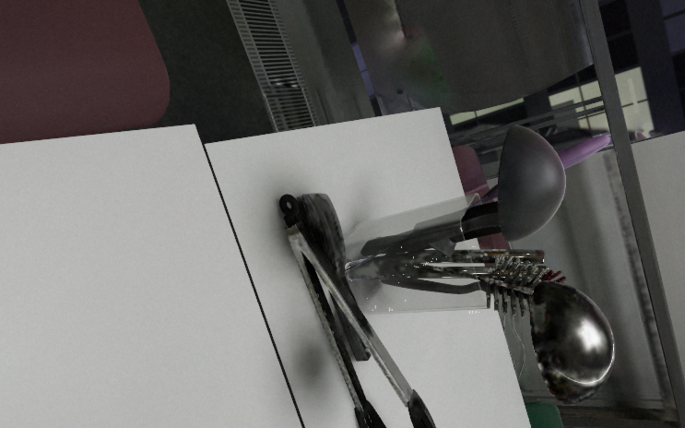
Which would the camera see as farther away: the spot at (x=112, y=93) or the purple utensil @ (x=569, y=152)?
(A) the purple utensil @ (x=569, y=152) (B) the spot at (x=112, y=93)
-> (B)
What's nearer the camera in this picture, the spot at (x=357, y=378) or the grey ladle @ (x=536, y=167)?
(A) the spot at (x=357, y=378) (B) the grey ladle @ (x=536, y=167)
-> (B)
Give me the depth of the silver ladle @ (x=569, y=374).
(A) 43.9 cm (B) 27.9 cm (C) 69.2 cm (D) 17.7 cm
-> (B)
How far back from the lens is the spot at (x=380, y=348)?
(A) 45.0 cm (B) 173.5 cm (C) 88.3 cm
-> (A)
